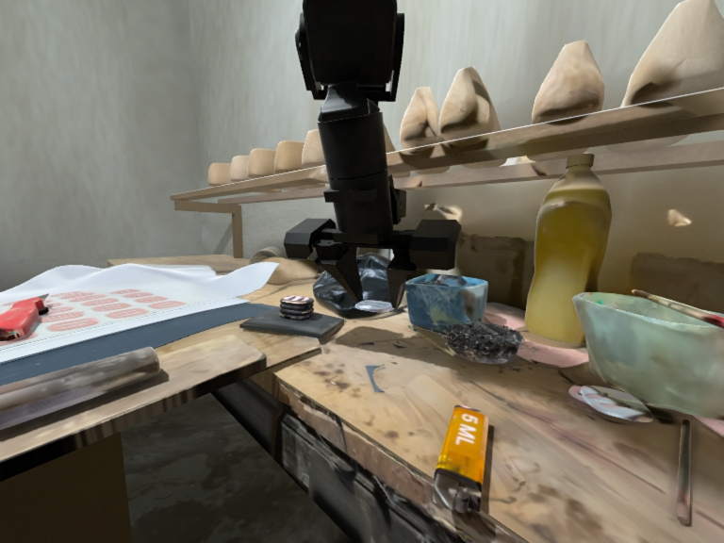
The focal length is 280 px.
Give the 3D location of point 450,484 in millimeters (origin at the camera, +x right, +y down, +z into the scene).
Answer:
(49, 117, 156)

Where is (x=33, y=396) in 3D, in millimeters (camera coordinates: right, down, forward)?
(-202, 77, 173)

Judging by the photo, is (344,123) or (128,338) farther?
(128,338)

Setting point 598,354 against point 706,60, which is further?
point 598,354

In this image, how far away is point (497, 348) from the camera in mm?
324

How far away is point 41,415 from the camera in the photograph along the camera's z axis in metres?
0.18

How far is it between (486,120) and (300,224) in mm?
233

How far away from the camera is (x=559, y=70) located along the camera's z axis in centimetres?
25.7

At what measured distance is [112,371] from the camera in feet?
0.66

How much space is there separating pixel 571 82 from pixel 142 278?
2.684 ft

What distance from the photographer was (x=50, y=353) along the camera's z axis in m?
0.28

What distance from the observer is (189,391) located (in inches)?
8.56

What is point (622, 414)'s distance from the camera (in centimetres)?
22.9

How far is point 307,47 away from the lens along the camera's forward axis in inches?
8.20

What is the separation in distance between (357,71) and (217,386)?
0.27 meters

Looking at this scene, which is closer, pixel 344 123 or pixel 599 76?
pixel 344 123

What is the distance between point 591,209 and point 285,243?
14.90 inches

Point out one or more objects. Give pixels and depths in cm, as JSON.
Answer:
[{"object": "yellow bottle", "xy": [567, 234], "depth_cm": 36.6}, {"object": "small orange rectangular block", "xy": [469, 457], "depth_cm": 17.3}, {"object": "white sheet", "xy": [89, 296], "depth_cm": 48.9}]
